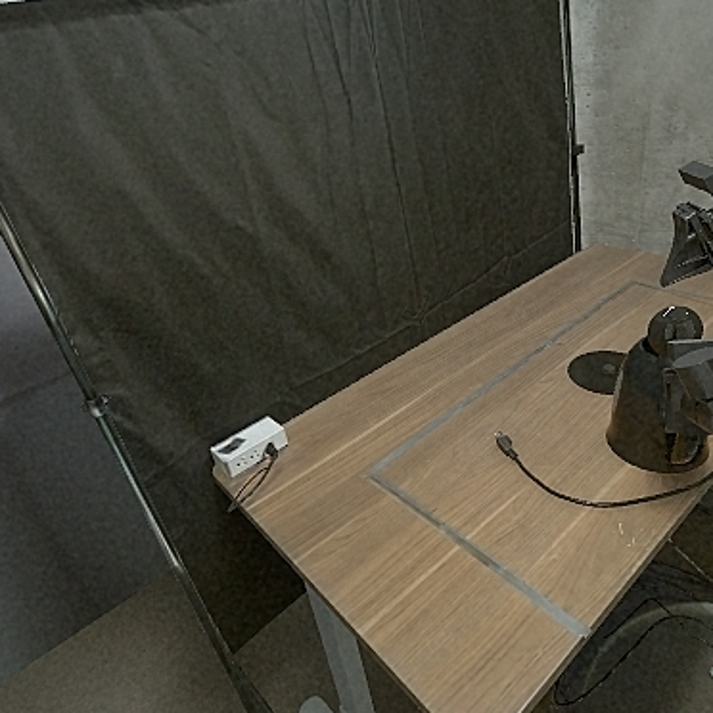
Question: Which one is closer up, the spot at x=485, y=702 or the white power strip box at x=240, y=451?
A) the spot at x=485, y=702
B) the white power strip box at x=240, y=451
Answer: A)

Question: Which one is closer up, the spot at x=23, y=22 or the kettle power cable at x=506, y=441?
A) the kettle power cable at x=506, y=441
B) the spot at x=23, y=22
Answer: B)

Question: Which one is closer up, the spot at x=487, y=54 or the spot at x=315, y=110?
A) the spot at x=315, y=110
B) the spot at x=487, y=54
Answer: A)

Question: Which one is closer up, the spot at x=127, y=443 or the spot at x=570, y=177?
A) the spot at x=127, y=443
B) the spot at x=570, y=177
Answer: A)

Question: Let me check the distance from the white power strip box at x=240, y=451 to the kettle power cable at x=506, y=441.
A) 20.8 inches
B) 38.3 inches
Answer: A)

